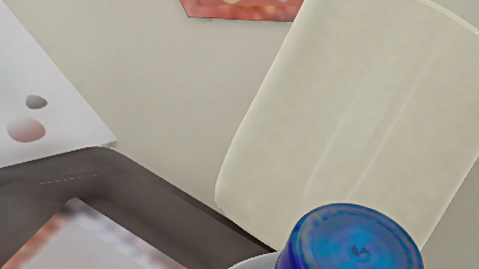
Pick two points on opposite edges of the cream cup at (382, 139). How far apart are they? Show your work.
Real span: about 8.3 cm
Opposite edges: (264, 79), (462, 181)
Span in pixels = sqrt((462 - 264)^2 + (181 - 79)^2) = 223 px
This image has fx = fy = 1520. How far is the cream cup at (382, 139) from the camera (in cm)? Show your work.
Depth = focal length * real span / span in pixels = 1520 * 8.3 / 223 = 56.6 cm
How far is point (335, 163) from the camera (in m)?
0.540
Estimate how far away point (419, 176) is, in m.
0.548
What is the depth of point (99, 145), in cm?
61.7
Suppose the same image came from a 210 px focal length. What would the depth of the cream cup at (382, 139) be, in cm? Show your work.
Depth = focal length * real span / span in pixels = 210 * 8.3 / 223 = 7.8 cm
